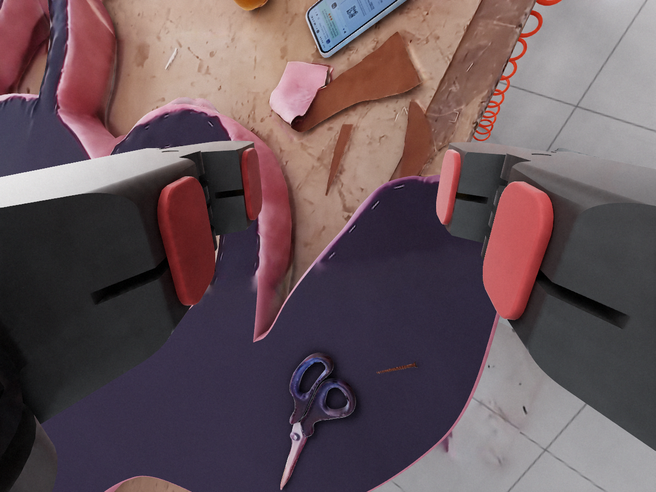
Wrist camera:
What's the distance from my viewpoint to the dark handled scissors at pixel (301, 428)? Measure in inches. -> 14.5 in from the camera.
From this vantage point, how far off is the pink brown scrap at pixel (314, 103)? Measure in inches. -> Roughly 17.1 in from the viewpoint.
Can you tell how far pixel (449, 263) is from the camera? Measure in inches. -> Its depth is about 11.6 in.
